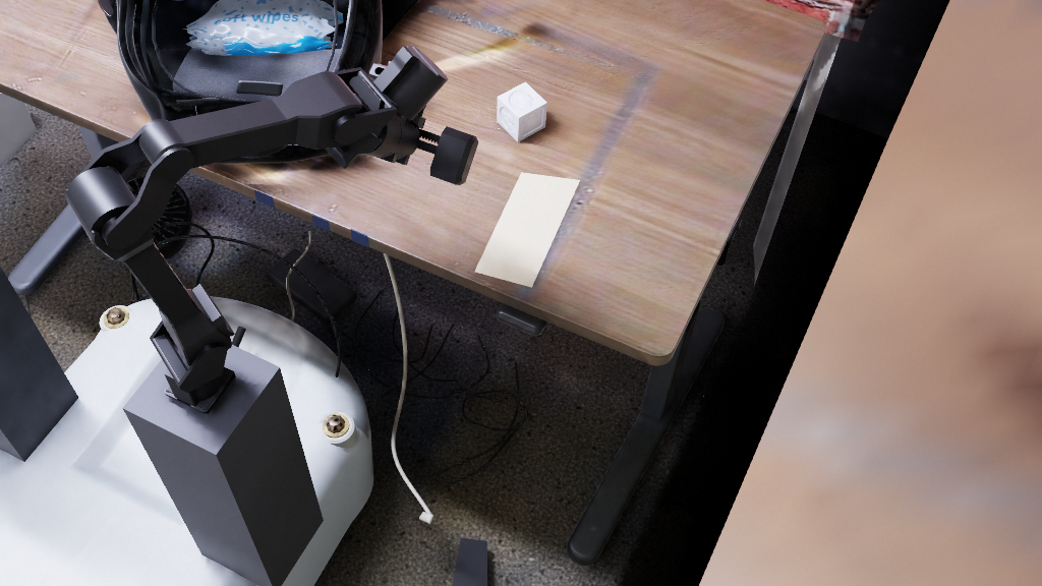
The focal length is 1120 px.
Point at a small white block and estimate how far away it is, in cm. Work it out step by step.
Pixel: (525, 120)
Endpoints: (503, 93), (540, 130)
Apparent size = sqrt((540 - 503)^2 + (130 - 93)^2) = 52 px
True size ≈ 7.9 cm
Distance from the camera = focal length * true size / apparent size = 1120 * 7.9 / 52 = 170.2 cm
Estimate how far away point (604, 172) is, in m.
1.64
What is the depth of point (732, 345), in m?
2.49
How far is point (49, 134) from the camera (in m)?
2.78
